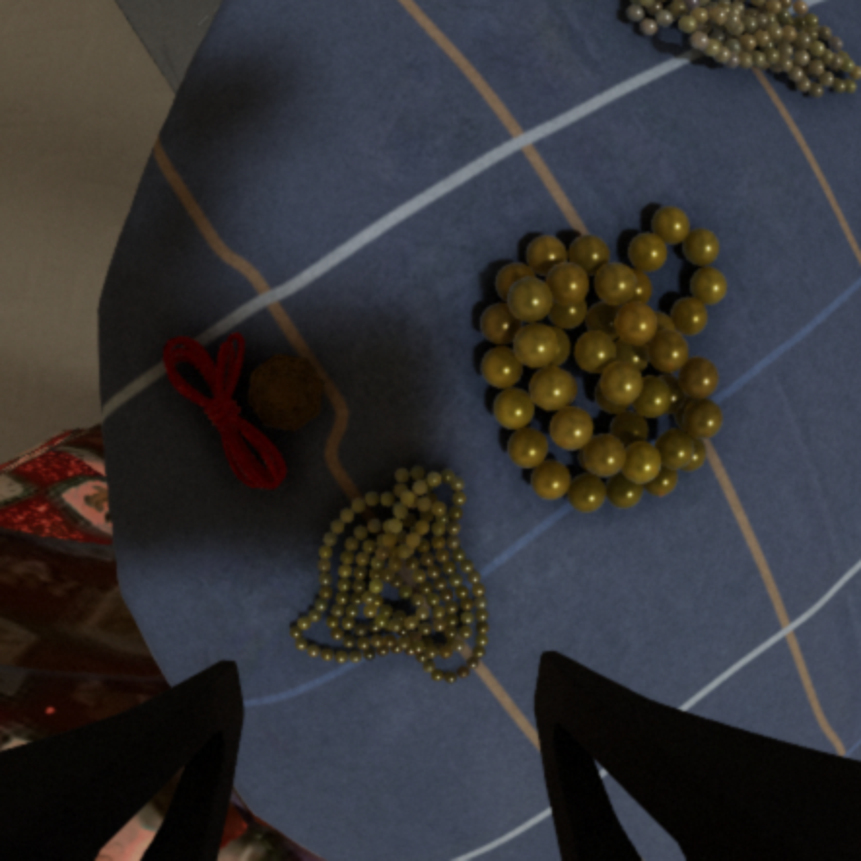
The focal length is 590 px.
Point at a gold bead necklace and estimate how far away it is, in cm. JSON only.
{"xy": [605, 449], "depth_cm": 14.0}
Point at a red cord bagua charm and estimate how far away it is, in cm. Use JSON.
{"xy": [228, 413], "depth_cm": 15.6}
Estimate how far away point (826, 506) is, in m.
0.16
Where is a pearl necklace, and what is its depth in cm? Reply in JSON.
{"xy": [696, 20], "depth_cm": 13.2}
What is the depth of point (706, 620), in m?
0.17
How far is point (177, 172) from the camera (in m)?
0.16
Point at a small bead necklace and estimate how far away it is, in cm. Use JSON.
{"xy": [455, 580], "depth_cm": 16.3}
